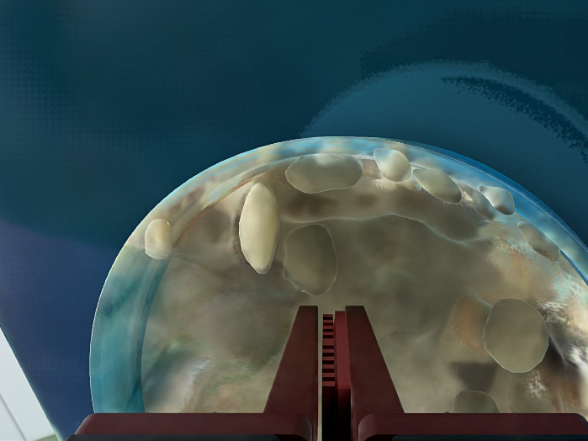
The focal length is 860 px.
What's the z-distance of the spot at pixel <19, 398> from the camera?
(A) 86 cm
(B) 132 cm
B
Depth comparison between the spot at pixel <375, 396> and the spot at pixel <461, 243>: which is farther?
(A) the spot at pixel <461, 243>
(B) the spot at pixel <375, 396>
A
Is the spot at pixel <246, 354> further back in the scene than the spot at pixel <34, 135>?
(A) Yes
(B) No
B
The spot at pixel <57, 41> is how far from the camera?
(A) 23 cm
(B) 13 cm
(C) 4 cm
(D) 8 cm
A
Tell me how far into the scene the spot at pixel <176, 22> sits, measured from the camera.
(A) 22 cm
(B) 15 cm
A
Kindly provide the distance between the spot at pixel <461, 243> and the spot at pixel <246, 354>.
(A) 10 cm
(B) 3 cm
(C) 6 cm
C
